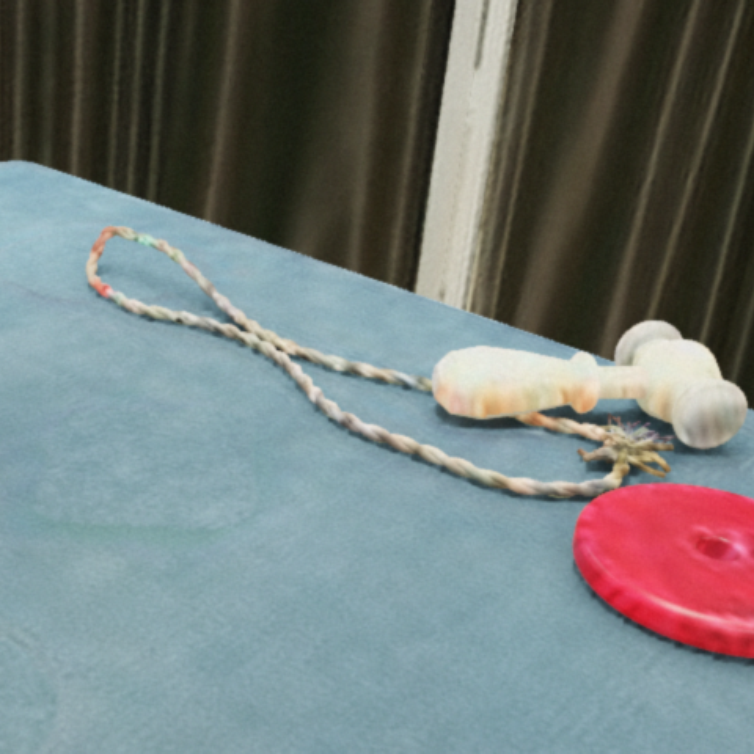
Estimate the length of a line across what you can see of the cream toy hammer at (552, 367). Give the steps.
Actual size ≈ 12.2 cm
Opposite edges: (447, 353), (742, 393)
Size in pixels = √((742 - 447)² + (393 - 353)²) = 298 px
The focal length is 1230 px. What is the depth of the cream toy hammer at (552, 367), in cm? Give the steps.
Depth = focal length · actual size / size in pixels = 1230 · 12.2 / 298 = 50.4 cm
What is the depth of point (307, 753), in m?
0.333
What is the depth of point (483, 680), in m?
0.367
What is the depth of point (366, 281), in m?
0.690
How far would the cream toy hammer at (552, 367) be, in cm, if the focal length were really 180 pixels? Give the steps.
Depth = focal length · actual size / size in pixels = 180 · 12.2 / 298 = 7.4 cm
